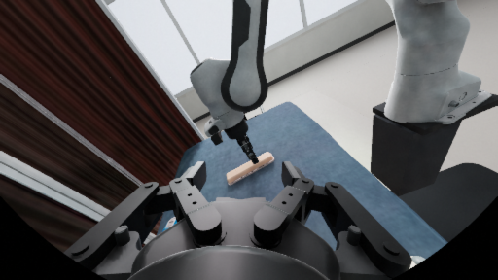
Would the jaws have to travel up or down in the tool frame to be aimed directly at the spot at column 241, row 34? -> up
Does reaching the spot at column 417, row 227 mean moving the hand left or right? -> right
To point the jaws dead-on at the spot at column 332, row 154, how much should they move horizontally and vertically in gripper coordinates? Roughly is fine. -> 28 centimetres right and 10 centimetres down
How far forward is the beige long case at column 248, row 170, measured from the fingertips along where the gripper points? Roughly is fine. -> approx. 37 centimetres
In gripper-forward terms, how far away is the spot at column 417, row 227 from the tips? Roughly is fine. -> approx. 9 centimetres
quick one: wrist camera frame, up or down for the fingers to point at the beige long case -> down
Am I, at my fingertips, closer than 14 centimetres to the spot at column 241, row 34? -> no
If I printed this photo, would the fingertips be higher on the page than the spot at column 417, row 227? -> yes
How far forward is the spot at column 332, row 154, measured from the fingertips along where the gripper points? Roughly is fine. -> approx. 32 centimetres
